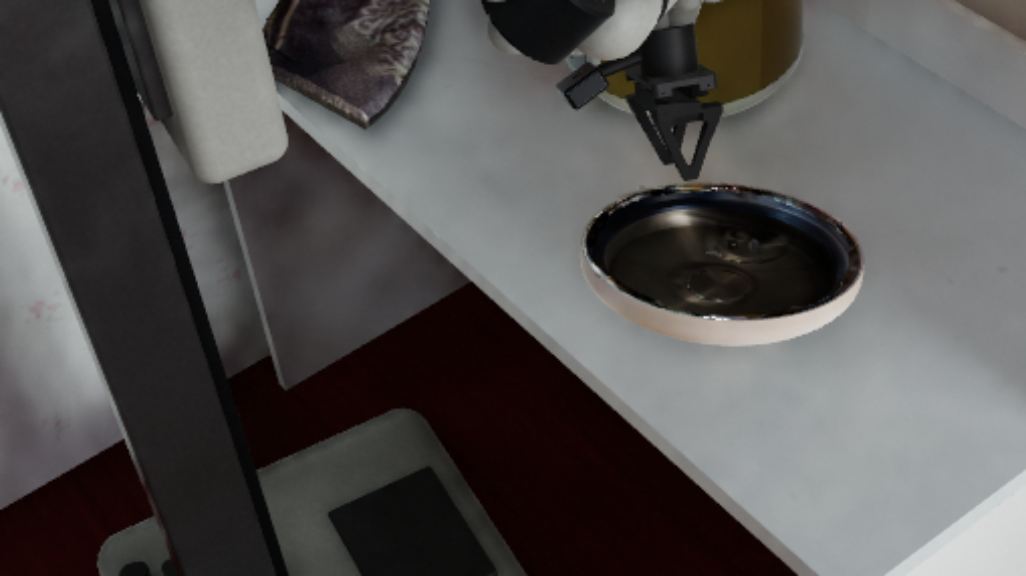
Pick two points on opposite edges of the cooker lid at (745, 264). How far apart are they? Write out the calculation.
Physical size ≈ 26.0 cm
Endpoints: (580, 264), (864, 264)
Size in the image = 864 - 580 = 284 px
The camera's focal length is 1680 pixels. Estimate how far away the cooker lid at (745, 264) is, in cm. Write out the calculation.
Distance = focal length · physical size / size in the image = 1680 · 26.0 / 284 = 153.8 cm
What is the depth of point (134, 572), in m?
2.099
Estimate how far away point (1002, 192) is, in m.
1.718
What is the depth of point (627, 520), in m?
2.384
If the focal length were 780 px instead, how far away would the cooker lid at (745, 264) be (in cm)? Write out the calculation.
Distance = focal length · physical size / size in the image = 780 · 26.0 / 284 = 71.4 cm
